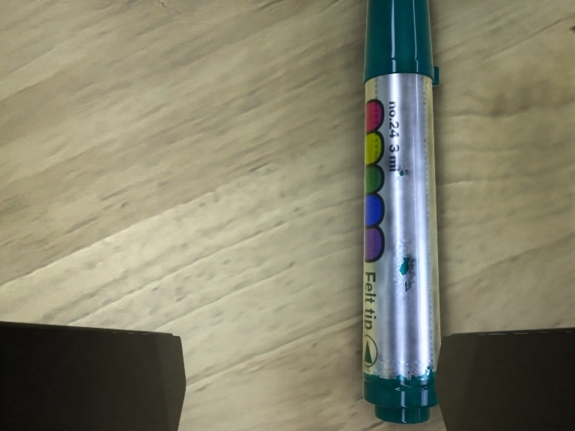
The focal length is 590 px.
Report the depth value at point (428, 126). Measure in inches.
approximately 5.8 inches

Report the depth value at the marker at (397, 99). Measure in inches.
approximately 5.7 inches

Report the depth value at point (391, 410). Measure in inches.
approximately 5.6 inches

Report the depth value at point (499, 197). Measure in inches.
approximately 6.3 inches

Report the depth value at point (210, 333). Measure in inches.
approximately 6.5 inches

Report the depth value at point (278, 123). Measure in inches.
approximately 6.5 inches

